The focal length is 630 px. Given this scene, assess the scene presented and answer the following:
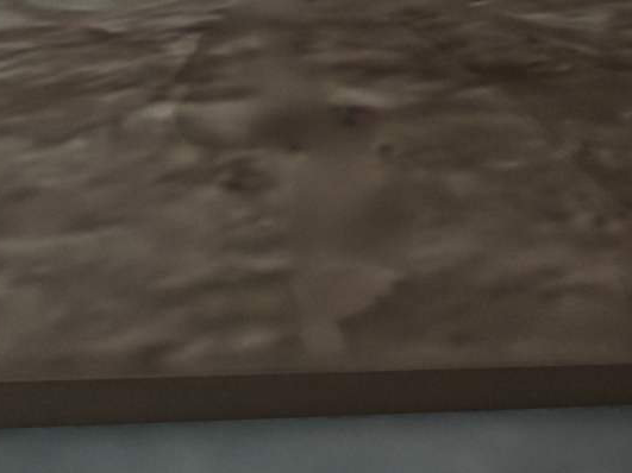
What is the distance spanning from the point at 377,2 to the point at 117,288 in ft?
0.427

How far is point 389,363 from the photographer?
0.386ft

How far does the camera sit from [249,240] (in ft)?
0.448

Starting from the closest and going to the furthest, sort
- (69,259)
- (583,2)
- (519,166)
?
1. (69,259)
2. (519,166)
3. (583,2)

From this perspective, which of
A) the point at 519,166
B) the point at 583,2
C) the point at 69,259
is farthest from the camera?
the point at 583,2

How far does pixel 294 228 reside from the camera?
13.9 cm

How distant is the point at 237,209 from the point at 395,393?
0.173 ft

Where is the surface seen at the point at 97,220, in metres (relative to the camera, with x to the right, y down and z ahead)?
(-0.046, -0.003, 0.139)

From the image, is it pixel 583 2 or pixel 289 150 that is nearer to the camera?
pixel 289 150

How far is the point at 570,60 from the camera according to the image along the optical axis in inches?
7.42

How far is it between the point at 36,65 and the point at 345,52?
0.084 m

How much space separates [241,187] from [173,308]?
0.116 ft

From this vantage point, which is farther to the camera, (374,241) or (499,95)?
(499,95)

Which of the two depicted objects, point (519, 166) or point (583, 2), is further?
point (583, 2)

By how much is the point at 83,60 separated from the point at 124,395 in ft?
0.326

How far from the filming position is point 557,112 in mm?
171

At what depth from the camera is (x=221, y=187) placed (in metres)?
0.147

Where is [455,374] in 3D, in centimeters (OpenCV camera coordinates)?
(2.7, 2.7, 12.0)

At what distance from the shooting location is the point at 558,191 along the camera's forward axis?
0.150 meters

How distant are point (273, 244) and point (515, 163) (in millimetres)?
66

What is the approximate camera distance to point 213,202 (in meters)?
0.143

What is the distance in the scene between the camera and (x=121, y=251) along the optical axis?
13.3 cm

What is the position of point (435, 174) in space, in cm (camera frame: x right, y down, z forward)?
(2.9, -1.5, 15.2)
